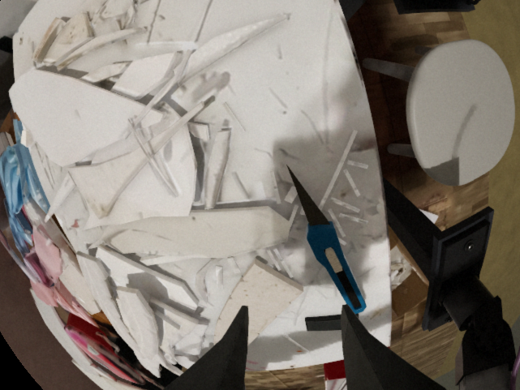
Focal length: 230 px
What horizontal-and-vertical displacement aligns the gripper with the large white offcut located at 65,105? 22.8 cm left and 14.9 cm up
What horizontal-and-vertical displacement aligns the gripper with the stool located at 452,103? 27.6 cm right and 18.9 cm up
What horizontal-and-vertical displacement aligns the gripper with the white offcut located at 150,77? 11.4 cm left and 15.8 cm up
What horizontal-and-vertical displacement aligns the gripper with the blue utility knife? 2.8 cm right and 2.2 cm up
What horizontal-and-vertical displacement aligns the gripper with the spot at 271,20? 1.6 cm left and 19.6 cm up
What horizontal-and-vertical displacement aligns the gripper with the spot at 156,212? 12.3 cm left and 4.4 cm up
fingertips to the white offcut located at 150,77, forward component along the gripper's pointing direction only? 5.0 cm
